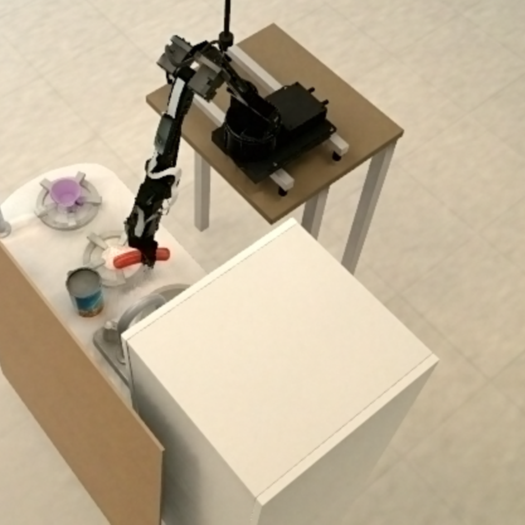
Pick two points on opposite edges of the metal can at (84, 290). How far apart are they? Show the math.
Physical size ≈ 9.6 cm
Endpoints: (81, 267), (88, 317)
Size in the image = √((88 − 81)² + (317 − 267)²) = 50 px
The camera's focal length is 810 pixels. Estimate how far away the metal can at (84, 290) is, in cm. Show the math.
Distance = focal length × physical size / size in the image = 810 × 9.6 / 50 = 155.5 cm
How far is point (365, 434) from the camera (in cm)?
110.4
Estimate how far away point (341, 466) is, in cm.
116.7
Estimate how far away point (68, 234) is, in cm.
162.0
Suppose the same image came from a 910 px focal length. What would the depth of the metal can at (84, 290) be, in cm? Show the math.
Distance = focal length × physical size / size in the image = 910 × 9.6 / 50 = 174.7 cm
